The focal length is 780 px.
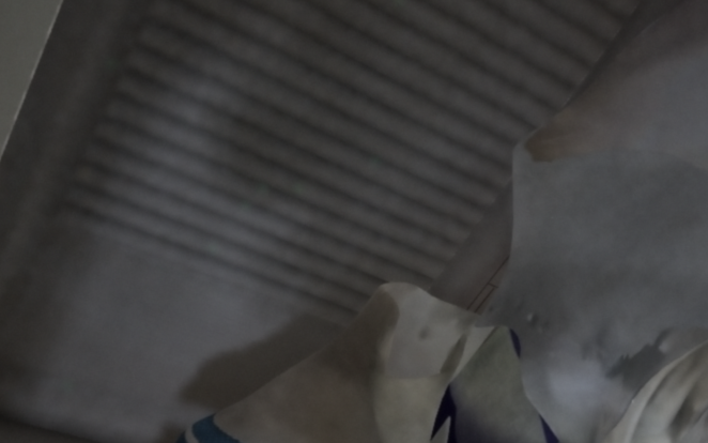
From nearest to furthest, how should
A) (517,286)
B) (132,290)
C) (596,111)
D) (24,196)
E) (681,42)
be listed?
(681,42)
(596,111)
(517,286)
(24,196)
(132,290)

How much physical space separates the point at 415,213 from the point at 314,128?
64mm

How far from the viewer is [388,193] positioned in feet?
1.18

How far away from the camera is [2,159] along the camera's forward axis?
32.3cm

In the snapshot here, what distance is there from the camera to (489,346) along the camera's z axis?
365 mm

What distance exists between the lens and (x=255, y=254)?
36.9 centimetres

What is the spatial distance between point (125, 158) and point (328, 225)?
0.09 m

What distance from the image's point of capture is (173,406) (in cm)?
41.7

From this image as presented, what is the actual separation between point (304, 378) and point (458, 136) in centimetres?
12.6

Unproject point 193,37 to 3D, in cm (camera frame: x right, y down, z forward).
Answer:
(-6.3, -7.2, 31.1)

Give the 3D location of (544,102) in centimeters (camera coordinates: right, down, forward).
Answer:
(8.5, -5.3, 34.4)

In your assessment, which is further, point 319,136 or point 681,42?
point 319,136

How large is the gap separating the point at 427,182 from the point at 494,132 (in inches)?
1.51

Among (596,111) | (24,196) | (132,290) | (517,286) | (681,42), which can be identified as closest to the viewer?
(681,42)

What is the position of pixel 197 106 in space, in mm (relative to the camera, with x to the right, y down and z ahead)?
(-64, -47, 326)

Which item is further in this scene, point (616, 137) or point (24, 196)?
point (24, 196)

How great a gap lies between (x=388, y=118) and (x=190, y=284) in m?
0.12

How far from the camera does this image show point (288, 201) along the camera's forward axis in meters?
0.35

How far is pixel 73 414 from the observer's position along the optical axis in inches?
15.88

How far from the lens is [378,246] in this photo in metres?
0.37

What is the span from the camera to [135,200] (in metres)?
0.35

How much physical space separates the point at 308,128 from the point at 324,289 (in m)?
0.09

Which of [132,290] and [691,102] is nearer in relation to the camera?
[691,102]
